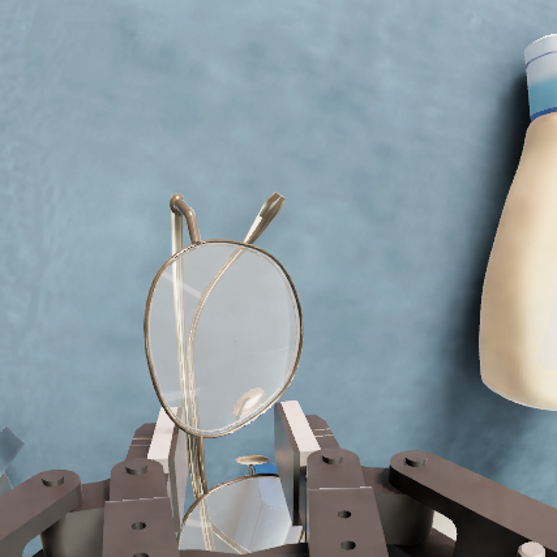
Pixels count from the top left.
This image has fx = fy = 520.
Query: Which object, the point at x=236, y=76 or the glasses at x=244, y=305, has more distance to the camera?
Result: The point at x=236, y=76.
Query: Ranking the yellow sauce bottle at x=549, y=316 and the point at x=491, y=1 by distance from the camera, which comes out farther?
Result: The point at x=491, y=1.
Query: I need the depth offset of the point at x=108, y=352 relative to the point at x=328, y=510, please. (in cm) A rough figure will do.
Result: 12 cm.
Query: distance from camera to the point at x=412, y=208, in cm? A rough figure will do.
Result: 21 cm.
Query: Now find how far the glasses at x=244, y=305 is from the point at x=328, y=510. (in cm) A rough figure will do.
Result: 7 cm.
Query: For this image, determine the depth of the point at x=47, y=457. (in cm) A rough figure will do.
Result: 20 cm.
Query: Find the depth of the point at x=334, y=138. (in cm) A rough figure will do.
Result: 21 cm.
